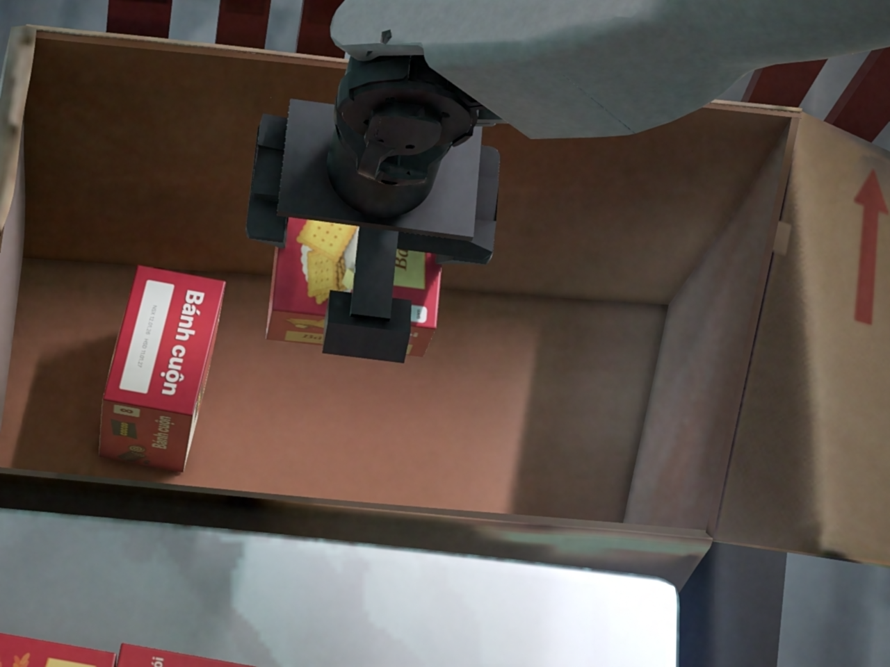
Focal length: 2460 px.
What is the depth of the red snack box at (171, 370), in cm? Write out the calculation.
Actual span ≈ 6.3 cm
Endpoints: (112, 358), (207, 378)
Span in pixels = sqrt((207 - 112)^2 + (378 - 358)^2) = 97 px
Distance = focal length * actual span / span in pixels = 2460 * 6.3 / 97 = 159.8 cm
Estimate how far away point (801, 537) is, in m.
1.449
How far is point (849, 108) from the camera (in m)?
1.599
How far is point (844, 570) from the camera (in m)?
2.261
